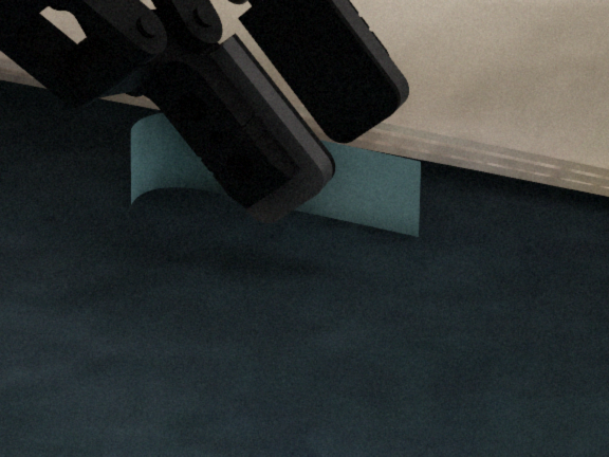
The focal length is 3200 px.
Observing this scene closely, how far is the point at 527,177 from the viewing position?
2.369 feet

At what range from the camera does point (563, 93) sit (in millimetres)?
752

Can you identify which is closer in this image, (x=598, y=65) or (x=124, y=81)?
(x=124, y=81)

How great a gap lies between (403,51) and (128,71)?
13.1cm

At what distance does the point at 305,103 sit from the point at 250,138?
5.2cm

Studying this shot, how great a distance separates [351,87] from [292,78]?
0.048ft

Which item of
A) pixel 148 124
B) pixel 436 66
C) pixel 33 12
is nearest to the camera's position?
pixel 33 12

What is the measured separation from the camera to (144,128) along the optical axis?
2.344 ft

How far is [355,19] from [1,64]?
0.10 meters

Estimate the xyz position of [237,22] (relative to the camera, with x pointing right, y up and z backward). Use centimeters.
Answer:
(-1.6, 5.1, -78.5)

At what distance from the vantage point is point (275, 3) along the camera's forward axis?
0.71 m

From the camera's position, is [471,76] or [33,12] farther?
[471,76]

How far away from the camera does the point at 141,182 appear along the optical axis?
28.32 inches

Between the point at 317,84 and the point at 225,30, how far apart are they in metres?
0.07

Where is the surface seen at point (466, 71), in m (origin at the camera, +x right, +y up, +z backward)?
(0.039, 0.037, -0.762)

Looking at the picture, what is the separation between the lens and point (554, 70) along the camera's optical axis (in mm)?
764

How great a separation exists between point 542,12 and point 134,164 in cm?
13.3

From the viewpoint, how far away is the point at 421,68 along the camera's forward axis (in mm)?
763

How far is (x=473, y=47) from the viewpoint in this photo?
77.5 centimetres

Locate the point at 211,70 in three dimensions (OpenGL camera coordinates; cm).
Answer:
(-1.9, 3.3, -67.2)

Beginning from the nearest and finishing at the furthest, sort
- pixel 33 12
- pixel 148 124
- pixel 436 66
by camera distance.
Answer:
pixel 33 12
pixel 148 124
pixel 436 66

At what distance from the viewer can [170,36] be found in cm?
66.7

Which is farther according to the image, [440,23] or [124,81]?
[440,23]
